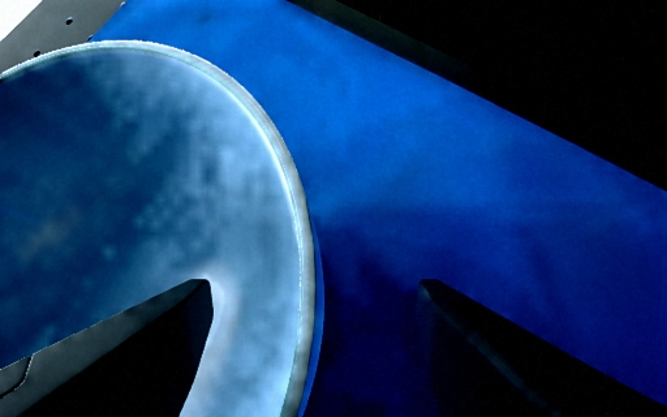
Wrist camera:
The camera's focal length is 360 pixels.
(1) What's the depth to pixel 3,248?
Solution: Around 13.8cm.
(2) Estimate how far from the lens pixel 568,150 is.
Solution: Around 13.9cm.
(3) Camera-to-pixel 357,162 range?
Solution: Around 15.7cm.
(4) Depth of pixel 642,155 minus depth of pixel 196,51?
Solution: Around -6.7cm.
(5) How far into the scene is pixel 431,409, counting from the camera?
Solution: Around 12.3cm.
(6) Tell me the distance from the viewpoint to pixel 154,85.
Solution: Around 11.5cm.
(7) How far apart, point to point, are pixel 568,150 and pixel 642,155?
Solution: Around 2.6cm.
